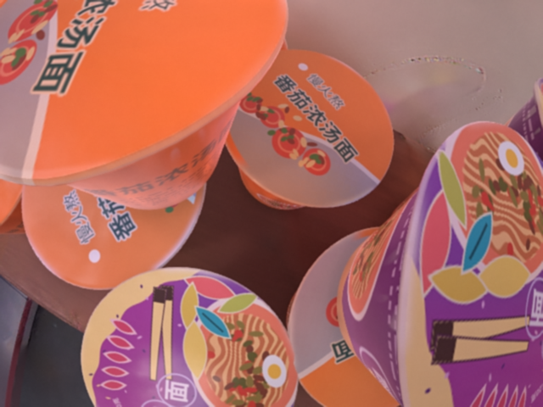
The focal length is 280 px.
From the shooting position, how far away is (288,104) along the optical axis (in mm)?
194

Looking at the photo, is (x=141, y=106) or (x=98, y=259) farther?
(x=98, y=259)

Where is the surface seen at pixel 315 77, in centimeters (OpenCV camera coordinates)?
(3.5, -10.0, 20.6)

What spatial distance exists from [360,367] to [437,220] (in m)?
0.133

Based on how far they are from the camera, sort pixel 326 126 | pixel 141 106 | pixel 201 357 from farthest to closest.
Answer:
1. pixel 326 126
2. pixel 201 357
3. pixel 141 106

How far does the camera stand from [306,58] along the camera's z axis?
0.688ft

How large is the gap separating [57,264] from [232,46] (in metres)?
0.163

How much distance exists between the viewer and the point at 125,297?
0.463 ft

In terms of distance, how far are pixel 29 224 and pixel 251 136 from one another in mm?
167

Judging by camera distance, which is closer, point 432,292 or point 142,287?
point 432,292

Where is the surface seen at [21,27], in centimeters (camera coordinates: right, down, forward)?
(-9.5, -6.7, 6.0)

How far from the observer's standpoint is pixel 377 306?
3.51 inches

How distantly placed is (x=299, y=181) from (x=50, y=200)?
16.9 centimetres

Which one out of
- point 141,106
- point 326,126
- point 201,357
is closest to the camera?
point 141,106

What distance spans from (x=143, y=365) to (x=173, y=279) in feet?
0.185

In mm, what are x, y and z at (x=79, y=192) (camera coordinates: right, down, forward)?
(-124, -7, 152)

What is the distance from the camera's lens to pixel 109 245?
0.148 m

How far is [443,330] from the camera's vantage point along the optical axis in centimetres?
6.0

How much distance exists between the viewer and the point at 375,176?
7.55 inches

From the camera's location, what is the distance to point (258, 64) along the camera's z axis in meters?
0.069

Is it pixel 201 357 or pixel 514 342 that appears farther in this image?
pixel 201 357

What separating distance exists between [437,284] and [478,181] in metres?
0.041

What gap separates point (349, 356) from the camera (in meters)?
0.154
